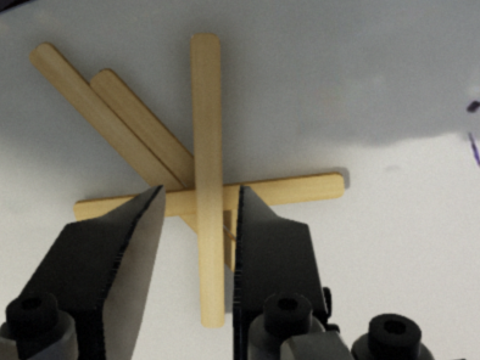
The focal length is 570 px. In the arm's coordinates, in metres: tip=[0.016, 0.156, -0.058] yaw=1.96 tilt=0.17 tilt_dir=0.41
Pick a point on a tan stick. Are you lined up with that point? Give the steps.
Tan stick: pixel (317, 184)
Spot straight below the gripper: (211, 126)
Gap right in the picture ≈ 0.034 m
Gap up in the picture ≈ -0.023 m
Picture right, in the arm's axes = (cos(yaw), sin(yaw)) = (cos(1.96), sin(1.96)) = (-0.379, 0.925)
Picture up, in the arm's axes = (-sin(yaw), cos(yaw)) = (-0.925, -0.379)
Move = gap right × picture right + gap up × picture up = 0.034 × (-0.379, 0.925) + (-0.023) × (-0.925, -0.379) = (0.008, 0.040) m
New position = tip + move = (0.016, 0.156) + (0.008, 0.040) = (0.024, 0.196) m
Distance to move = √(0.008² + 0.040²) = 0.041 m
Lined up (within 0.02 m)? 0.041 ≥ 0.02, so no
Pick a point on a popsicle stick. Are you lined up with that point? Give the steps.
Popsicle stick: pixel (83, 91)
Spot straight below the gripper: (211, 126)
Gap right in the picture ≈ -0.039 m
Gap up in the picture ≈ 0.010 m
Picture right, in the arm's axes = (cos(yaw), sin(yaw)) = (cos(1.96), sin(1.96)) = (-0.379, 0.925)
Picture up, in the arm's axes = (-sin(yaw), cos(yaw)) = (-0.925, -0.379)
Move = gap right × picture right + gap up × picture up = -0.039 × (-0.379, 0.925) + 0.010 × (-0.925, -0.379) = (0.006, -0.040) m
New position = tip + move = (0.016, 0.156) + (0.006, -0.040) = (0.022, 0.116) m
Distance to move = √(0.006² + (-0.040)²) = 0.040 m
Lined up (within 0.02 m)? 0.040 ≥ 0.02, so no
